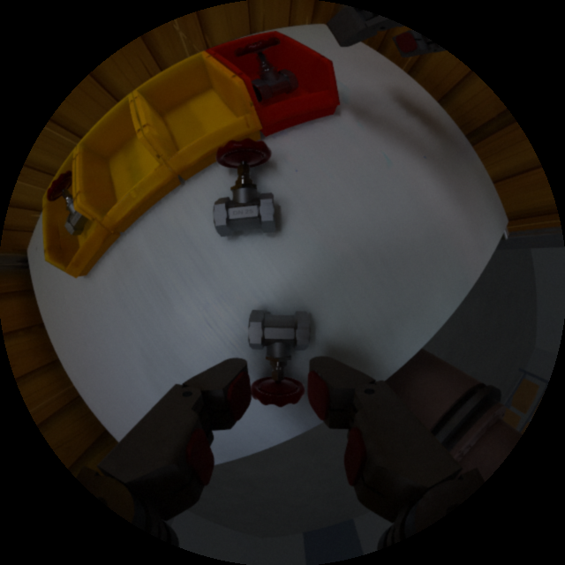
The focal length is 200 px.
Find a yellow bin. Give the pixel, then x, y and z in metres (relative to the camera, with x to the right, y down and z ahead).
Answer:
(212, 101), at (-0.110, -0.284, 0.199)

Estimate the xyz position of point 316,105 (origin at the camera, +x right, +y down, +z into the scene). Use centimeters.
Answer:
(4.5, -23.3, 18.1)

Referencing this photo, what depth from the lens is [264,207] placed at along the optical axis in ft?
0.60

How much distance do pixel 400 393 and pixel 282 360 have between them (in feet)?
0.71

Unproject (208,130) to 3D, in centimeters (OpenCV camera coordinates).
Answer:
(-10.4, -21.4, 20.3)

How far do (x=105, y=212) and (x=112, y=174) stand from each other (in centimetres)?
9.6

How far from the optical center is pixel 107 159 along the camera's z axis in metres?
0.19

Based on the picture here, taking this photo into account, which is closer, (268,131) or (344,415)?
(344,415)

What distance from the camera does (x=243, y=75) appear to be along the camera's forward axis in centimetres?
12.5

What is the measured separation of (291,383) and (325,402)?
0.388 ft

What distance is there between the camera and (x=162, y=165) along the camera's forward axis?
0.557 feet

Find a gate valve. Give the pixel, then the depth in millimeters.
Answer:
[282, 331], 191 millimeters

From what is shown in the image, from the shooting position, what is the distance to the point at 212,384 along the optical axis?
4.00 inches

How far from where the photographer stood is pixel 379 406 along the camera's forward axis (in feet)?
0.23

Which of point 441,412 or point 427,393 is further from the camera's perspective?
point 427,393

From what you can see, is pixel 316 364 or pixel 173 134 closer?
pixel 316 364

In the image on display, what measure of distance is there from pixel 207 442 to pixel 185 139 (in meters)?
0.33

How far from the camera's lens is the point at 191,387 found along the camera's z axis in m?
0.09

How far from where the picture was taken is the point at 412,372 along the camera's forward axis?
0.25 meters
